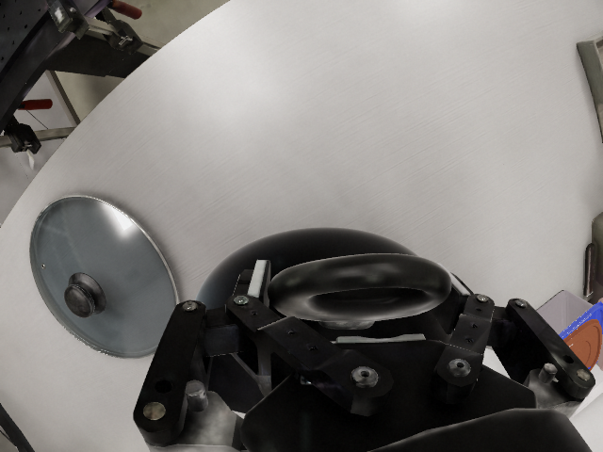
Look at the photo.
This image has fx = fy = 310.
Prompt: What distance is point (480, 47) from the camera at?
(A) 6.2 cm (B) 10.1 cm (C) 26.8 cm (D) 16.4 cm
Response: (C)

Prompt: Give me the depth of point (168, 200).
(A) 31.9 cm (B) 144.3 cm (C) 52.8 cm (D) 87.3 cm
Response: (A)

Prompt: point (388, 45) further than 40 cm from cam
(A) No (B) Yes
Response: (A)

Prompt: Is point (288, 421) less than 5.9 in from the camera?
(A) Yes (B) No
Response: (A)

